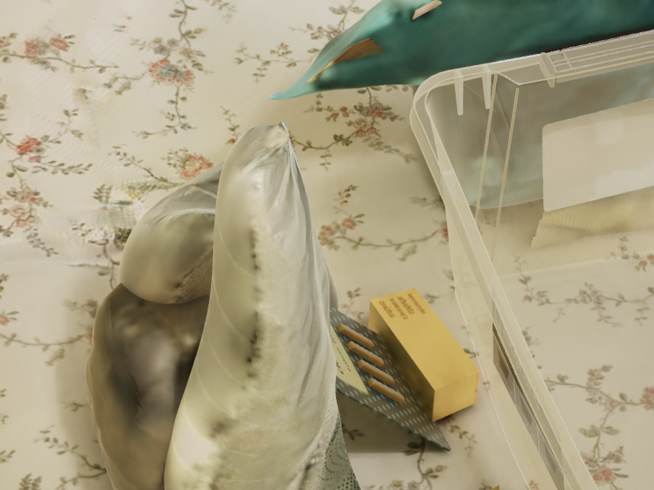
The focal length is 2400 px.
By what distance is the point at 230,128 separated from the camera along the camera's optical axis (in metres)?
2.289

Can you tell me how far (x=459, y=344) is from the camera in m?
2.125

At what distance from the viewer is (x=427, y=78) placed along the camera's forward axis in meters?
2.044

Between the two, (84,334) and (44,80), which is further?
(44,80)

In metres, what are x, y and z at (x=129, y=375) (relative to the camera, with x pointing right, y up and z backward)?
(-0.157, -0.104, -1.914)

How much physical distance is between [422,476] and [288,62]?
0.511 metres

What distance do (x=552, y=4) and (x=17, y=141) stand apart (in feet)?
1.762

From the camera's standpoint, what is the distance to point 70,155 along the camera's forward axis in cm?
223.0

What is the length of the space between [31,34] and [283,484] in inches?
26.66

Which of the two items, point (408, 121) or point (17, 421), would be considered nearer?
point (17, 421)

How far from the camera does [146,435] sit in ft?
6.192

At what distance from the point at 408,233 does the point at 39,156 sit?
34.9 cm

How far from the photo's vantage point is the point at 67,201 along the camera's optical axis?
219.8 cm

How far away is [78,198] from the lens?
86.66 inches

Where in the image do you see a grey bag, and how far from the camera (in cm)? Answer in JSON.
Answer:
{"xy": [236, 276], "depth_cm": 179.7}

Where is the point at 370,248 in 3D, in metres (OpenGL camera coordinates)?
(0.040, -0.003, -2.196)

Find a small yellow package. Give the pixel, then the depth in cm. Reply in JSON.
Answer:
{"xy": [428, 341], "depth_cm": 206.0}

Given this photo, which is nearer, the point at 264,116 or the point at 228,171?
the point at 228,171

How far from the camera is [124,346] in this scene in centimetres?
193.0
